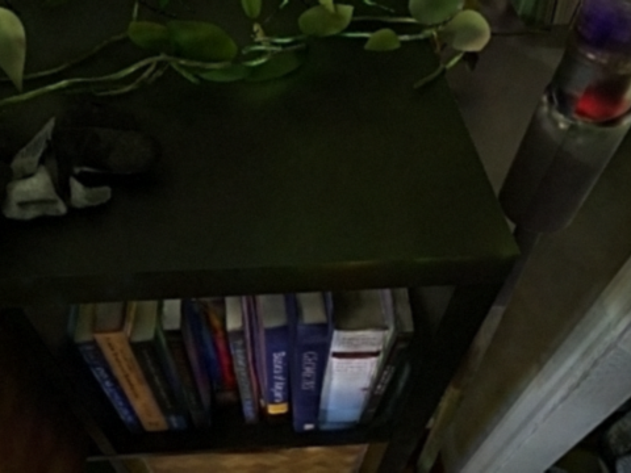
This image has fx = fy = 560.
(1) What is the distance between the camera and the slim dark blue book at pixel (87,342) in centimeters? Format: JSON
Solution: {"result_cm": 51}
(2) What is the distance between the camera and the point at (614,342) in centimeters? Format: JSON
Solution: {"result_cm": 89}
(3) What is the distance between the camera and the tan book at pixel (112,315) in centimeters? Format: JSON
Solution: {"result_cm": 51}
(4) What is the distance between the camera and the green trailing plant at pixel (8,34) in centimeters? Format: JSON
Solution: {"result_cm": 43}
